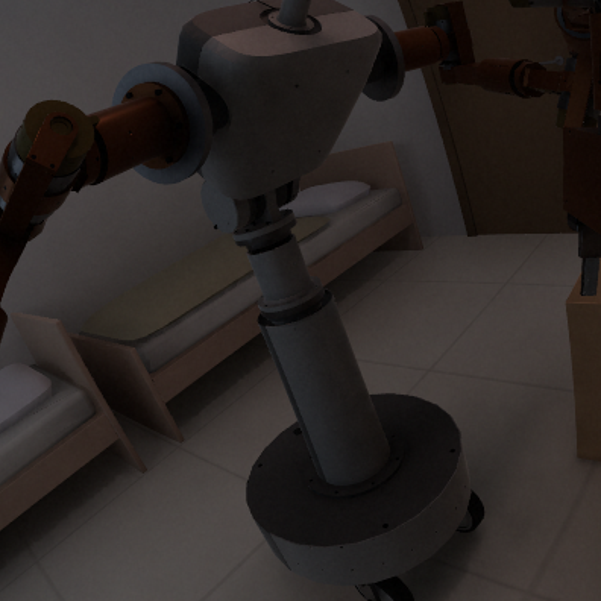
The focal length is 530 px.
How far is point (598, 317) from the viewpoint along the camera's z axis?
1.127 metres

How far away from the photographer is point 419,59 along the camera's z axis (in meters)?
0.896

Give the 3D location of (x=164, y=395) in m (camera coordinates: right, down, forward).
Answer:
(-0.582, 0.399, 2.165)

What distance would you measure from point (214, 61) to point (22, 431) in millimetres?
1696

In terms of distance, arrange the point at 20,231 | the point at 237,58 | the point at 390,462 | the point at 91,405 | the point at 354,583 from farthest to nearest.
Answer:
the point at 91,405
the point at 390,462
the point at 354,583
the point at 237,58
the point at 20,231

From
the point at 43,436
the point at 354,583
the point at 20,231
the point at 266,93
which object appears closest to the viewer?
the point at 20,231

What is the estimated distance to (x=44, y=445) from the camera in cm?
181.1

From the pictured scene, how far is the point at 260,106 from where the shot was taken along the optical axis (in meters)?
0.670

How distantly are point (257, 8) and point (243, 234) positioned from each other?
0.405 meters

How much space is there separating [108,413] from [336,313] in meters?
1.336

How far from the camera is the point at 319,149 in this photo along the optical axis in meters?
0.867

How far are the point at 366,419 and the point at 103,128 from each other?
2.628ft

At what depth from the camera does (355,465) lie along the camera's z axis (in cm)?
109.9

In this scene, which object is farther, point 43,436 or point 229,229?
point 43,436

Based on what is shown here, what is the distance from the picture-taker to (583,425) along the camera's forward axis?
4.229 ft

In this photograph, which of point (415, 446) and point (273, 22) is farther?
point (415, 446)

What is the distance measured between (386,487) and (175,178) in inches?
30.90

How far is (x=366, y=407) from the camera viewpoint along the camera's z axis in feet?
3.598

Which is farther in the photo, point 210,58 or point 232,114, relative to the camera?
point 232,114

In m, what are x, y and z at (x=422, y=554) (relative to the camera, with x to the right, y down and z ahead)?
(0.262, 0.540, 1.010)

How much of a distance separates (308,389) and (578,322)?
69.5 centimetres

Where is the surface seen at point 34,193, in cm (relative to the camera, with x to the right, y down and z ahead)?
(-25.2, -10.6, 45.0)

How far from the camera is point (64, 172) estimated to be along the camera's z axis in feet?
1.523
